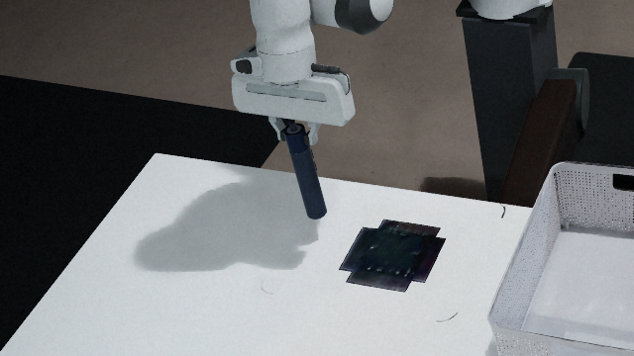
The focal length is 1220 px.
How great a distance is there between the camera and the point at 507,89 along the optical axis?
2496mm

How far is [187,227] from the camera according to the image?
210.5 cm

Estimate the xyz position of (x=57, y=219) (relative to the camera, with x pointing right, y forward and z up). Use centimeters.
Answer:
(-72.9, 341.9, -11.6)

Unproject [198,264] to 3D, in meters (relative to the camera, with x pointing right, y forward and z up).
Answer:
(-0.198, 2.028, -0.145)

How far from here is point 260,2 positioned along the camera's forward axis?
1768 millimetres

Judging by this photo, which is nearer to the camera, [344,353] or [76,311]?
[344,353]

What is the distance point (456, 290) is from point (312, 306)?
0.225 m

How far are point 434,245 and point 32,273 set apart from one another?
1628 millimetres

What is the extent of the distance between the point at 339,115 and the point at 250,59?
0.160m

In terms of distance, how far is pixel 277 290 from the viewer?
1944 mm

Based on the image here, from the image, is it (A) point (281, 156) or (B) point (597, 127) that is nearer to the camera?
(B) point (597, 127)

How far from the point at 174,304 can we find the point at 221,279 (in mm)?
86

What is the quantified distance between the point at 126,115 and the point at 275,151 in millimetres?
559

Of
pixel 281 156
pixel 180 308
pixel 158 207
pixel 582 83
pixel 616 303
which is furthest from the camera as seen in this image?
pixel 281 156

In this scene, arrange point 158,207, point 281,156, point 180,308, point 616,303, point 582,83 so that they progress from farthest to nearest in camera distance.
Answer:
point 281,156
point 582,83
point 158,207
point 180,308
point 616,303

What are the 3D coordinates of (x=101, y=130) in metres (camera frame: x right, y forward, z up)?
(-0.658, 3.710, 0.147)

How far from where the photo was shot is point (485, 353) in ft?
5.773

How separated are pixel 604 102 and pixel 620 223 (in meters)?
0.798

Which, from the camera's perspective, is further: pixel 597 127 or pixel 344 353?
pixel 597 127

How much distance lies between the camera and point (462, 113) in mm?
3432

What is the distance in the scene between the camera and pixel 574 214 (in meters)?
1.906

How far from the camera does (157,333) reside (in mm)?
1923

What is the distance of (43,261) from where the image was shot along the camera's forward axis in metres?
3.291
